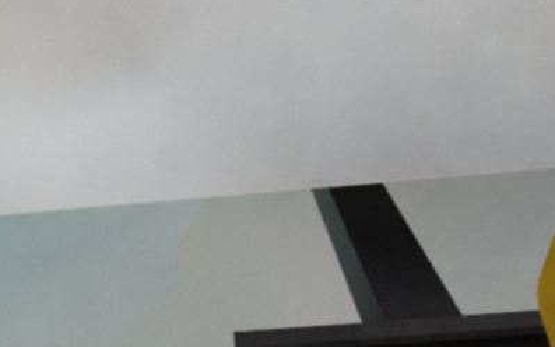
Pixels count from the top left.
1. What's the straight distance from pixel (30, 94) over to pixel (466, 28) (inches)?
Somewhere around 7.5 in.
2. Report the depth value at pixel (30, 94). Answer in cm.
It's about 29.0 cm away.
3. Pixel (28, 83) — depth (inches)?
The depth is 11.3 in.
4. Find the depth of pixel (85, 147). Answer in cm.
The camera is 30.4 cm from pixel (85, 147).
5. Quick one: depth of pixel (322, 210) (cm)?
Pixel (322, 210) sits about 57.9 cm away.
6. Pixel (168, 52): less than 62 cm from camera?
Yes
